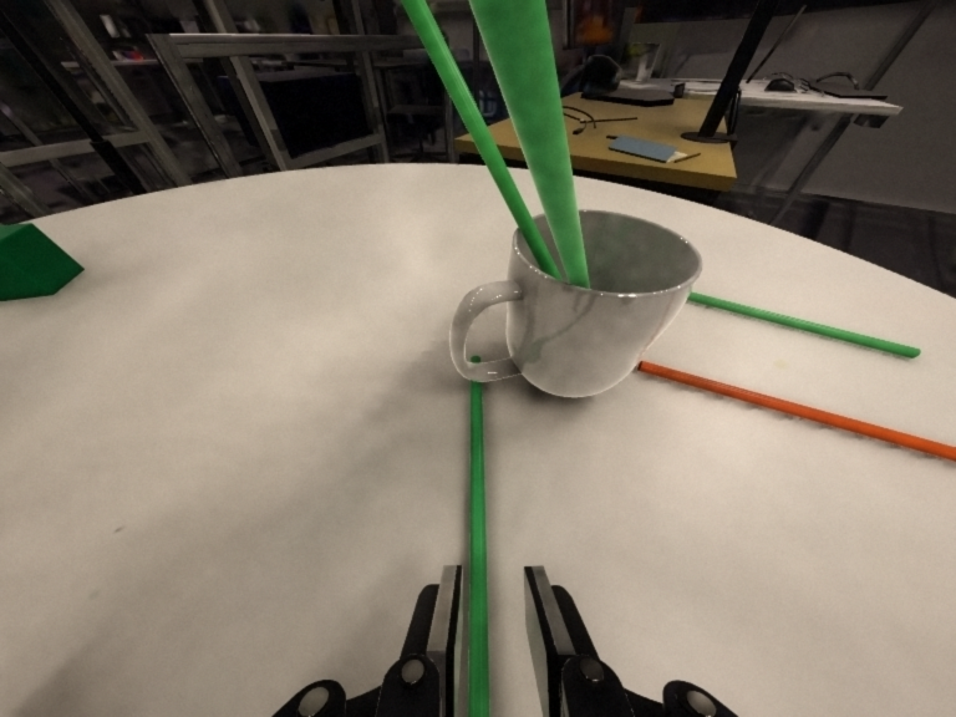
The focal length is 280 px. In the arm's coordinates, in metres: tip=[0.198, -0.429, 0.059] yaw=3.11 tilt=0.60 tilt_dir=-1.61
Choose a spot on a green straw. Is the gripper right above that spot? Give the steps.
Green straw: pixel (474, 664)
Spot straight below the gripper: (489, 599)
Offset right in the image: about -0.006 m
Offset up in the image: about -0.019 m
Image right, in the arm's axes = (cos(yaw), sin(yaw)) = (cos(3.11), sin(3.11)) = (-1.000, 0.032)
Image up, in the arm's axes = (-sin(yaw), cos(yaw)) = (-0.032, -1.000)
Move = offset right * image right + offset up * image up = -0.006 * (-1.000, 0.032) + (-0.019) * (-0.032, -1.000) = (0.007, 0.019) m
Goal = tip + move = (0.198, -0.429) + (0.007, 0.019) = (0.205, -0.410) m
Distance to move = sqrt(0.007^2 + 0.019^2) = 0.02025 m
Lined up (within 0.02 m)? 0.02025 >= 0.02, so no
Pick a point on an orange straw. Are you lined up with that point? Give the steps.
Orange straw: pixel (822, 415)
Spot straight below the gripper: (489, 599)
Offset right in the image: about 0.214 m
Offset up in the image: about 0.089 m
Image right, in the arm's axes = (cos(yaw), sin(yaw)) = (cos(3.11), sin(3.11)) = (-1.000, 0.032)
Image up, in the arm's axes = (-sin(yaw), cos(yaw)) = (-0.032, -1.000)
Move = offset right * image right + offset up * image up = 0.214 * (-1.000, 0.032) + 0.089 * (-0.032, -1.000) = (-0.217, -0.082) m
Goal = tip + move = (0.198, -0.429) + (-0.217, -0.082) = (-0.019, -0.511) m
Distance to move = sqrt((-0.217)^2 + (-0.082)^2) = 0.232 m
Lined up (within 0.02 m)? 0.232 >= 0.02, so no
